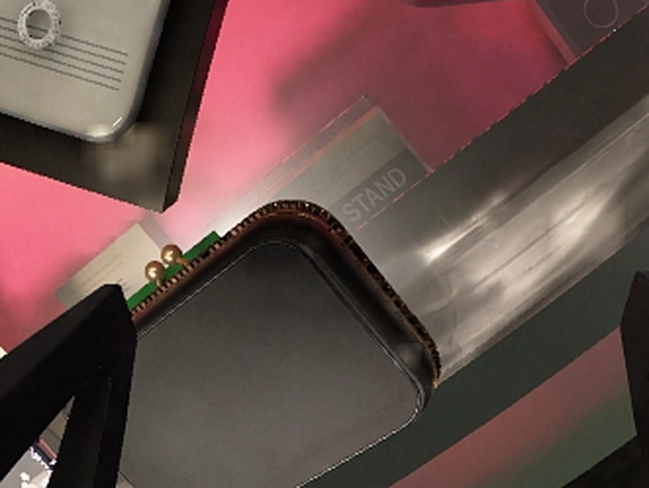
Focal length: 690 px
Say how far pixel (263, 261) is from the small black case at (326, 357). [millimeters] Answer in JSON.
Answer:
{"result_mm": 34}
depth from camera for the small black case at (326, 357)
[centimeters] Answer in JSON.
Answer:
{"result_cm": 19.9}
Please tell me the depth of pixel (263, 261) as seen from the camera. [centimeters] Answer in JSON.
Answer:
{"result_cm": 19.2}
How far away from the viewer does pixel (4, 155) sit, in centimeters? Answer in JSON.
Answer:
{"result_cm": 20.8}
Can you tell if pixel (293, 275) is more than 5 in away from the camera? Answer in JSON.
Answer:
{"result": true}
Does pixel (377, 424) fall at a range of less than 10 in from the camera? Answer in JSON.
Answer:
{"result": true}
